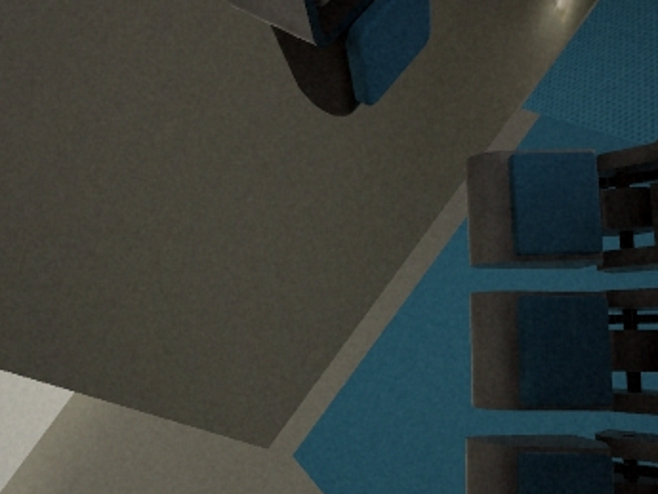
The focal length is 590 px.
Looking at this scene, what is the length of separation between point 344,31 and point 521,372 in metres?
0.073

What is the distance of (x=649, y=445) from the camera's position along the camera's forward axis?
0.117 metres

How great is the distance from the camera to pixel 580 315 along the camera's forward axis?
4.65 inches

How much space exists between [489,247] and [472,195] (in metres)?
0.013

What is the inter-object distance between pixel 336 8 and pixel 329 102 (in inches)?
0.88

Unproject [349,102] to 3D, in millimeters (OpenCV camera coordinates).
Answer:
(4, -27, 112)

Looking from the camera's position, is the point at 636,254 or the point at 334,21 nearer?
the point at 334,21

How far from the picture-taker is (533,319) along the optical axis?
11.8 cm

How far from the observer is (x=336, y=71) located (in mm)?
106

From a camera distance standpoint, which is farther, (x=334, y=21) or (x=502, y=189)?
(x=502, y=189)

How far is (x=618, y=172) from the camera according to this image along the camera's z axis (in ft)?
0.434

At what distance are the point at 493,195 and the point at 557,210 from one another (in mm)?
14

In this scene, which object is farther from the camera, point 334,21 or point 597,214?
point 597,214

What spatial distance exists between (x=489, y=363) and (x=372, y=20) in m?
0.070

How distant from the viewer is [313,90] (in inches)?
4.60

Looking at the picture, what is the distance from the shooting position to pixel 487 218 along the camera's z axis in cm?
12.7

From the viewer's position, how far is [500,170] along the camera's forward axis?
12.7 centimetres

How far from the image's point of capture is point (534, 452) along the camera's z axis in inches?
4.40

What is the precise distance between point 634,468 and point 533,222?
0.055 metres

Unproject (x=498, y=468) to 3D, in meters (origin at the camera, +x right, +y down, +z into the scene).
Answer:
(0.033, 0.042, 0.112)

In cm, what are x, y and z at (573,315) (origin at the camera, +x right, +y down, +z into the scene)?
(4.9, 1.4, 11.8)
